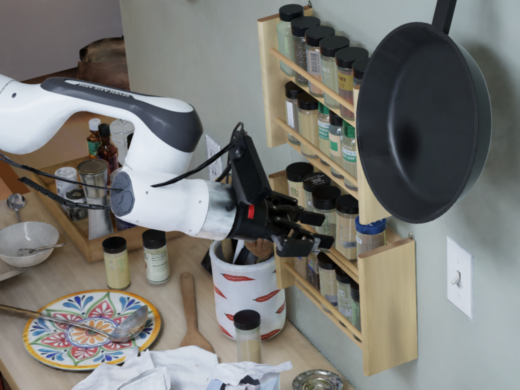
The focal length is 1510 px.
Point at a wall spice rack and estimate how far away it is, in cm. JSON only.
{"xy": [383, 288], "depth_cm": 239.9}
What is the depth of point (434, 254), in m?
2.346
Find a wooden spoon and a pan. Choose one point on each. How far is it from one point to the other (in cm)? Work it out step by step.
Wooden spoon: pixel (192, 335), depth ≈ 291.8 cm
Pan: pixel (423, 129), depth ≈ 206.9 cm
Difference across the image ≈ 50.5 cm
Depth difference = 291.8 - 206.9 = 84.9 cm
Straight-line distance = √(difference across the image² + depth difference²) = √(50.5² + 84.9²) = 98.8 cm
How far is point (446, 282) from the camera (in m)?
2.336
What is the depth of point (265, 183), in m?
2.244
